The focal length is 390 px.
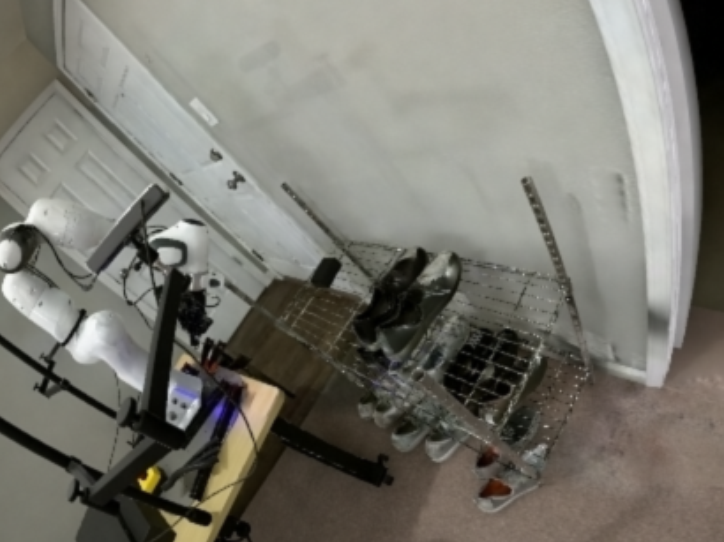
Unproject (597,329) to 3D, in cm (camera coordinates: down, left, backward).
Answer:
(16.0, -67.4, -97.5)

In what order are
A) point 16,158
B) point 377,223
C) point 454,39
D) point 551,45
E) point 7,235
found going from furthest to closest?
point 16,158, point 377,223, point 7,235, point 454,39, point 551,45

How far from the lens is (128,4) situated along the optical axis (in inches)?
33.53

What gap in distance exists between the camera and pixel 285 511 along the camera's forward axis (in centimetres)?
150.3

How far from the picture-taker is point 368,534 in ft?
4.054

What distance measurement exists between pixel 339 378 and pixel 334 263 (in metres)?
0.752

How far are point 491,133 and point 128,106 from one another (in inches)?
70.54

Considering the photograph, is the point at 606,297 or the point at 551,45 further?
the point at 606,297

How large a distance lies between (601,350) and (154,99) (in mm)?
1900

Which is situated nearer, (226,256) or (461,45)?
(461,45)

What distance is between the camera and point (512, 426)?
1.142m

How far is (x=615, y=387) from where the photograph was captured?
1.070 meters

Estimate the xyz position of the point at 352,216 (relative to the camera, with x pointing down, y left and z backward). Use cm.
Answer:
(-18.4, 3.3, -131.3)

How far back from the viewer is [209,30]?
0.824 meters

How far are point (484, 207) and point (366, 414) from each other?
105.3cm

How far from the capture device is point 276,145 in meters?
1.178

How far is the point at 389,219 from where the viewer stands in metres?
1.188
